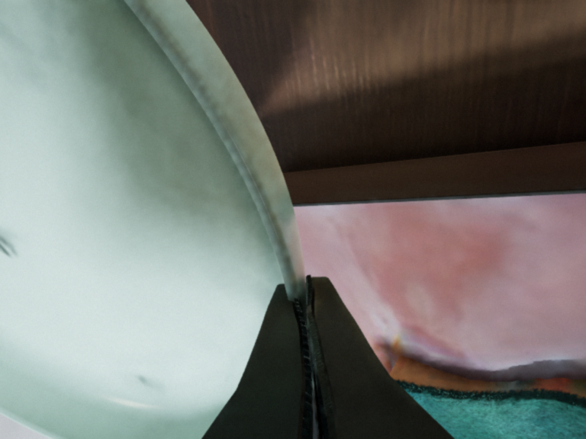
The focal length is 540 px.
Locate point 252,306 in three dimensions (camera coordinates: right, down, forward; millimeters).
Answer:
(-10, 20, 126)

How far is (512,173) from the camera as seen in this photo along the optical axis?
0.476 ft

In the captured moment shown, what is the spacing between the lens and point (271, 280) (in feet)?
0.385

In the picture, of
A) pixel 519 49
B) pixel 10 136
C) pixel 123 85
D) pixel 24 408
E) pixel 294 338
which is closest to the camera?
pixel 294 338

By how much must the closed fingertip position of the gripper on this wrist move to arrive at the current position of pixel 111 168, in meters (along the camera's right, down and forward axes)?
(-0.041, -0.028, 0.015)

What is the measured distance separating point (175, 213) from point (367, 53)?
0.101 m

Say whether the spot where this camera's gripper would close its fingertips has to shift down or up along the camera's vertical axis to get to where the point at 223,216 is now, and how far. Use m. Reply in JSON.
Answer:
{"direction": "up", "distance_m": 0.017}

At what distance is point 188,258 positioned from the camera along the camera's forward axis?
0.409 feet

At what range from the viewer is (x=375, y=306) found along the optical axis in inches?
9.30

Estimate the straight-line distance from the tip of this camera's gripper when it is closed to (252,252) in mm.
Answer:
20

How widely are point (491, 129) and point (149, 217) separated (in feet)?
0.374

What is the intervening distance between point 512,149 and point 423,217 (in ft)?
0.125

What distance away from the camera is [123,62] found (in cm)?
9.8

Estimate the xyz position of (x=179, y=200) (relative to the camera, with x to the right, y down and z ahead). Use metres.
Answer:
(-0.024, -0.004, 0.114)

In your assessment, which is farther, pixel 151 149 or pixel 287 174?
pixel 287 174

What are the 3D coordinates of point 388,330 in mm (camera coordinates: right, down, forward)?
(43, 50, 240)

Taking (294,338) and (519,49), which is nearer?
(294,338)

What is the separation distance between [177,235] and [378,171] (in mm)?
90

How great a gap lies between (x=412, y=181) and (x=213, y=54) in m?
0.100

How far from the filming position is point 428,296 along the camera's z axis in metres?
0.215

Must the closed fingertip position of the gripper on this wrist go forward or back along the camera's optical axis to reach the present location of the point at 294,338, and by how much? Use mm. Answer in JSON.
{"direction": "back", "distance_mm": 25}

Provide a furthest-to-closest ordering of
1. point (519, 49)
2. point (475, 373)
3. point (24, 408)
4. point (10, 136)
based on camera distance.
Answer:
1. point (475, 373)
2. point (24, 408)
3. point (519, 49)
4. point (10, 136)

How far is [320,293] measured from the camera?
8.9 cm

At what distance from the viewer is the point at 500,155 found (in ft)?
0.543

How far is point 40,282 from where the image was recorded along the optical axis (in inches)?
6.26
